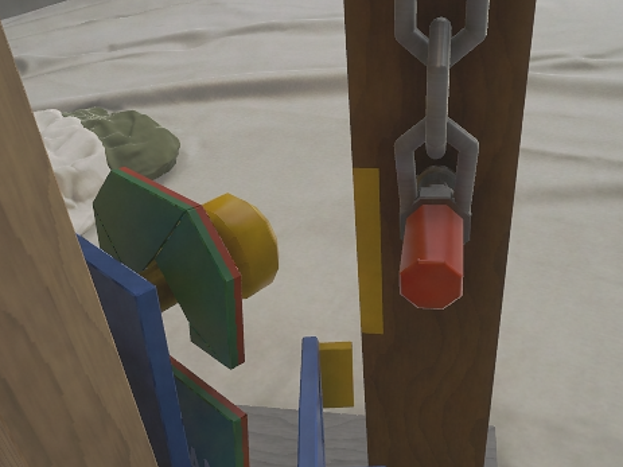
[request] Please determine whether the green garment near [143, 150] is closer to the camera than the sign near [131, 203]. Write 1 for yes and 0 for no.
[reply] 0
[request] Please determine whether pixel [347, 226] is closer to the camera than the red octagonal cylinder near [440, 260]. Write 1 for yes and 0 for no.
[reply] 0
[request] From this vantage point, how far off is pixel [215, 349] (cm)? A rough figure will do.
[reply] ~13 centimetres.
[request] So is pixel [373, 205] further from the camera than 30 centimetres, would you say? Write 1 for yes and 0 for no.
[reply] 0
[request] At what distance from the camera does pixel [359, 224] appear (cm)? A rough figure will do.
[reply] ~15 centimetres.
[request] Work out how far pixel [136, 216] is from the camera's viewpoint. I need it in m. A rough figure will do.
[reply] ~0.14 metres.
